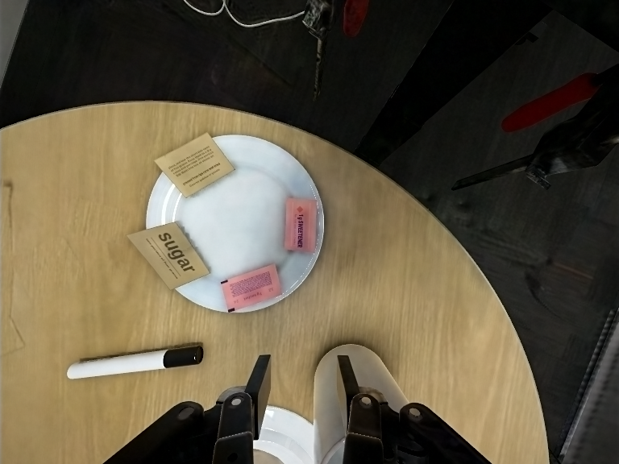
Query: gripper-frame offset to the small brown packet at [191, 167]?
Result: Left by 12.0 cm / up by 15.1 cm / forward by 10.4 cm.
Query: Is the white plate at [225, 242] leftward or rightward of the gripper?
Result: Left.
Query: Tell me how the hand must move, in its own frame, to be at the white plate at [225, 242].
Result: Left by 9.0 cm / up by 7.2 cm / forward by 11.8 cm.
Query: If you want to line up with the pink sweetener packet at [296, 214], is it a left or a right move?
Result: Left.
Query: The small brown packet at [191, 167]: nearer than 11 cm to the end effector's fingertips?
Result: No.
